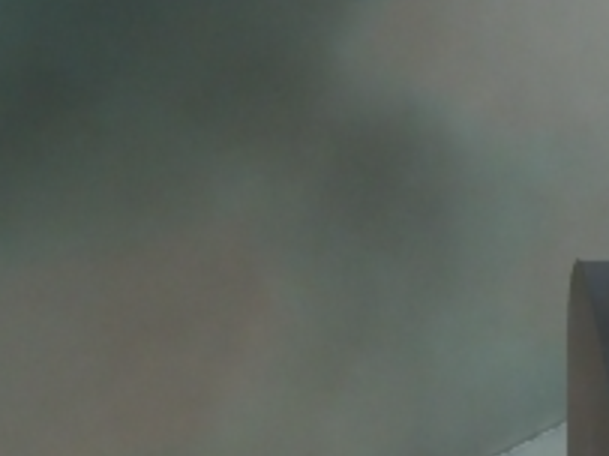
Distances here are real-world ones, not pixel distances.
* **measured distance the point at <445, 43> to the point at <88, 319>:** 42 mm
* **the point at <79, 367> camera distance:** 186 mm
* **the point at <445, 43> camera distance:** 204 mm
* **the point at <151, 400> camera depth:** 183 mm
